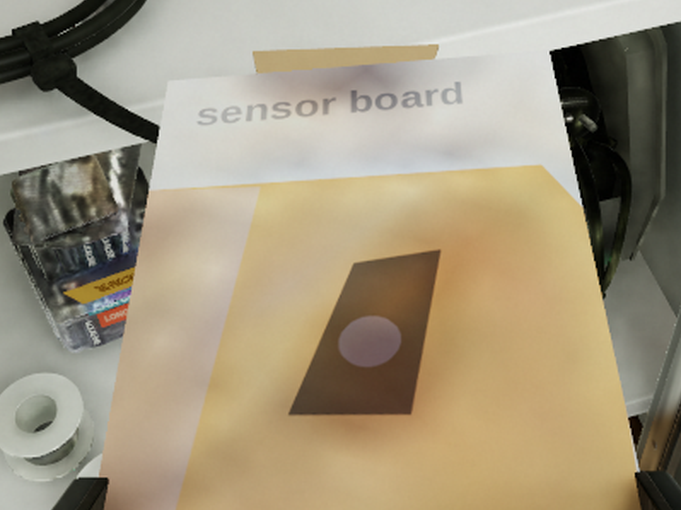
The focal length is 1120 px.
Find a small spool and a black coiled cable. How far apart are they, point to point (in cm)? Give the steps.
Small spool: at (16, 399), depth ≈ 62.5 cm
Black coiled cable: at (16, 58), depth ≈ 36.0 cm
Difference across the image ≈ 19.0 cm
Depth difference = 62.5 − 36.0 = 26.5 cm
Total distance = √(difference across the image² + depth difference²) = √(19.0² + 26.5²) = 32.6 cm
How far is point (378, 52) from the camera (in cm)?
24.6
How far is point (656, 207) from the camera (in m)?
0.636
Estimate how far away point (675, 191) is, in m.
0.644
